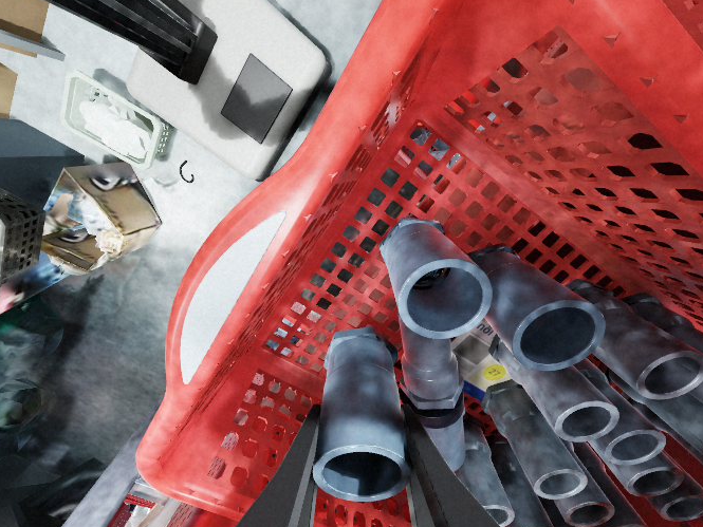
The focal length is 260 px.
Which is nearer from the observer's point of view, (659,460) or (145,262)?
(659,460)

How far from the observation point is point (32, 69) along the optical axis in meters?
0.938

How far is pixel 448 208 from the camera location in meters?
0.136

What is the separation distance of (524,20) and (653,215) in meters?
0.082

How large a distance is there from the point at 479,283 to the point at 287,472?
0.274 ft

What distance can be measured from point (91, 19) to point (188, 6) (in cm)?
39.6

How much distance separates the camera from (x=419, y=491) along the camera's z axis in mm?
89

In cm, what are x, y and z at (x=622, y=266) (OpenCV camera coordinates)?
(14.8, 0.2, 14.0)

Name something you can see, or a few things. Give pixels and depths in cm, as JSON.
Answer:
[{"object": "grey hex-ended fitting", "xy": [358, 425], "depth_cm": 8.7}, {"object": "red basket", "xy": [289, 219], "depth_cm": 6.2}]

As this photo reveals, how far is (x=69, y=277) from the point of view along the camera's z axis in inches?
50.56

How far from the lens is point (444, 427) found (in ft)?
0.476

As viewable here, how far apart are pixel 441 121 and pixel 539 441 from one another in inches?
7.16

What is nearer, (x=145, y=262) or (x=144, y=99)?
(x=144, y=99)

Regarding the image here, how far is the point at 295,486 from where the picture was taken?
0.224 feet

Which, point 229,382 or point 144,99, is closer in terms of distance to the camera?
point 229,382

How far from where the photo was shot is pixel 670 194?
7.3 cm

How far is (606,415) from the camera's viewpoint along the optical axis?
118mm

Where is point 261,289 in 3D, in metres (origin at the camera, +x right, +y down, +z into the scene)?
(-0.025, 0.007, 0.071)
